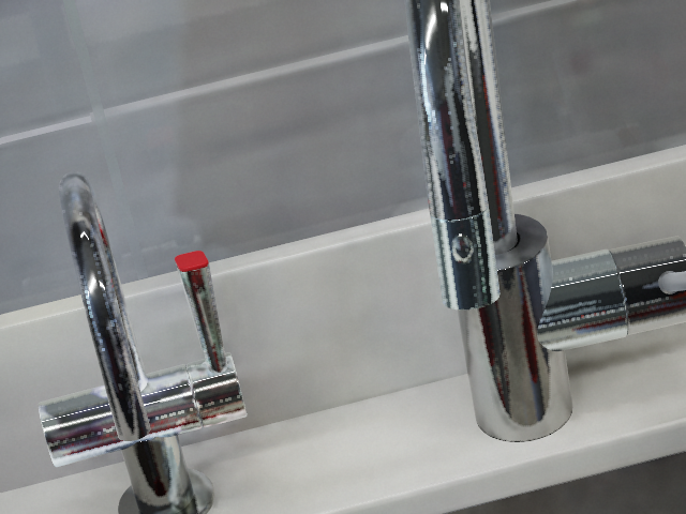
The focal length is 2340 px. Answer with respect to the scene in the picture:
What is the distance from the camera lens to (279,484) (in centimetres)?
124.4

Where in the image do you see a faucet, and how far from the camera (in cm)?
(453, 46), 92.3 cm

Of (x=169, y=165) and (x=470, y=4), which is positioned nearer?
(x=470, y=4)

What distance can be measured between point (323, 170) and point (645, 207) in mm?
178

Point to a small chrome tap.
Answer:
[131,402]

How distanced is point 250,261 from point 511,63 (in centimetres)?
17.3

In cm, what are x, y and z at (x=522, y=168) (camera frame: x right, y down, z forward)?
(9.6, -4.7, 125.3)

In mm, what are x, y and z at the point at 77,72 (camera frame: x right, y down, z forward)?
(-134, -93, 1178)

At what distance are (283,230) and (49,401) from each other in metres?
0.15

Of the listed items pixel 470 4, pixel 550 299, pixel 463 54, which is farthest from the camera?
pixel 550 299

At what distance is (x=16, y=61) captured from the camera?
116.9 cm

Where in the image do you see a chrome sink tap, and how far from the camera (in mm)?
(524, 336), 1203 mm

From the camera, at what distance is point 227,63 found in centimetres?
119.0

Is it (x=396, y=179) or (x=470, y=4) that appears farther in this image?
(x=396, y=179)

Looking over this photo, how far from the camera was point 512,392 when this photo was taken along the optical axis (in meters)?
1.22

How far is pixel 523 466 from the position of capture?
4.019 ft

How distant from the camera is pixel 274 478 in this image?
124.9 cm

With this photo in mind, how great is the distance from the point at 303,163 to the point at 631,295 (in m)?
0.18

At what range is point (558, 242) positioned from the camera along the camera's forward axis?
1.26 metres

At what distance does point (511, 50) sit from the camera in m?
1.22
